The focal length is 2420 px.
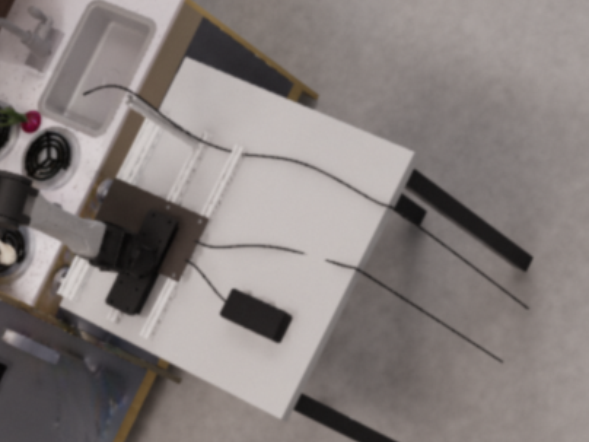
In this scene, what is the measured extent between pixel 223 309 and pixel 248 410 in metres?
0.748

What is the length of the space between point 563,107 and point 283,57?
69.1 cm

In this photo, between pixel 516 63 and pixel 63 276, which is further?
pixel 516 63

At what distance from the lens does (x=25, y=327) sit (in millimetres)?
4763

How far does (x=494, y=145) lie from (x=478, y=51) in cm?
21.9

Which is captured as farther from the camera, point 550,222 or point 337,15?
point 337,15

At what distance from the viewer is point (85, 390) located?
4.993m

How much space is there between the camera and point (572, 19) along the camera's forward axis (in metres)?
5.057

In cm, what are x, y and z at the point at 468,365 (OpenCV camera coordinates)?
(35.4, 29.4, 493.2)

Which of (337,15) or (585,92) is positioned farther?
(337,15)

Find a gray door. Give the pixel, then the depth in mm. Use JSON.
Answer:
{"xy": [64, 413], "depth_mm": 4964}

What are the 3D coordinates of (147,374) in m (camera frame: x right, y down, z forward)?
(-0.313, 0.327, 5.162)

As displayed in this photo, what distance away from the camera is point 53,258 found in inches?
186.44

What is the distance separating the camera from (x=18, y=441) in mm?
4870

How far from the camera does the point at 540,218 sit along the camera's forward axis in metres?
4.956

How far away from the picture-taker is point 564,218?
4.930m

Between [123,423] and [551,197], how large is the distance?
3.379ft

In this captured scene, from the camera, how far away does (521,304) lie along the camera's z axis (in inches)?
191.85

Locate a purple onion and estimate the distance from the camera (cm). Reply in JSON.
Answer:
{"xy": [28, 118], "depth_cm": 483.9}
